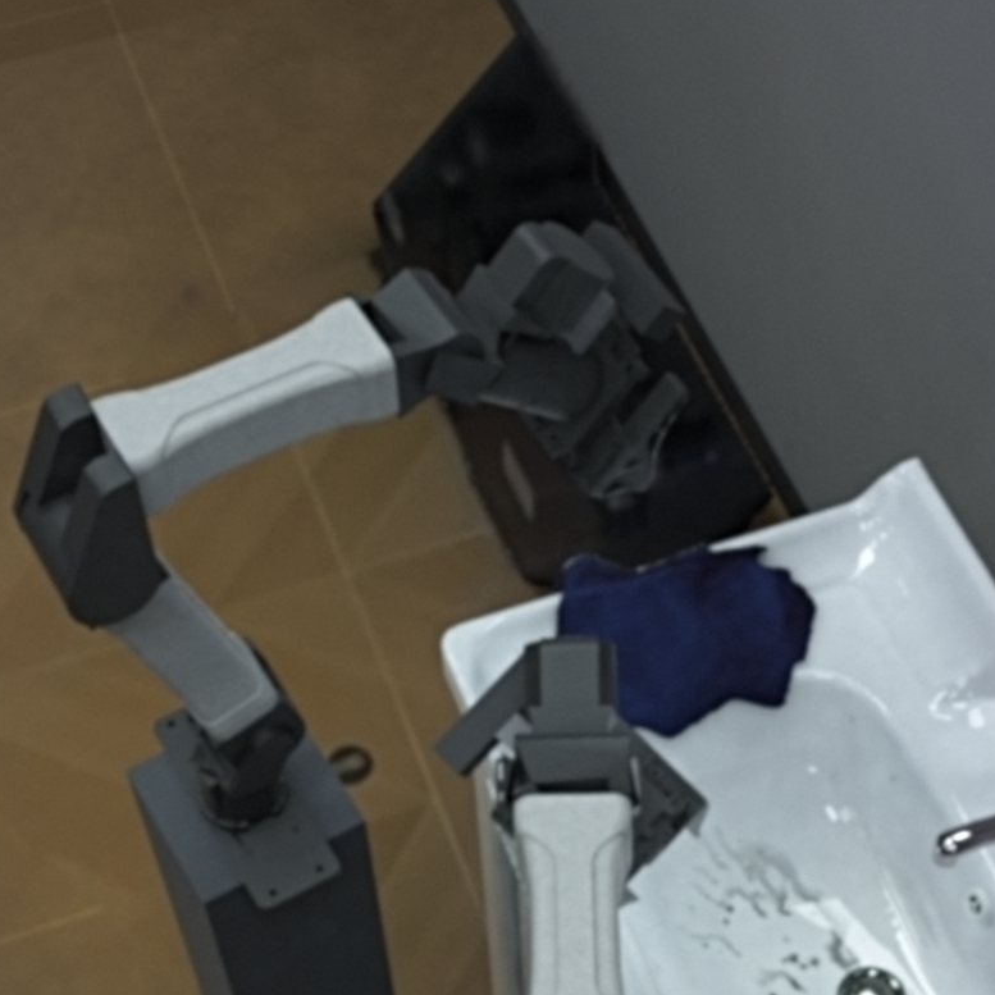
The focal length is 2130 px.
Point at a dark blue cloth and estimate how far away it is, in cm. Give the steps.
Position in the image: (721, 638)
Edges: (679, 553), (695, 724)
Size in the image = sqrt((695 - 679)**2 + (724 - 553)**2) = 172 px
Physical size ~ 15.2 cm
Distance from the camera = focal length * physical size / size in the image = 2130 * 15.2 / 172 = 188.2 cm
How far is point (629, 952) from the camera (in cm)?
163.2
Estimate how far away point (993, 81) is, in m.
1.912
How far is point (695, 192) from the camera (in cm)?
277.6
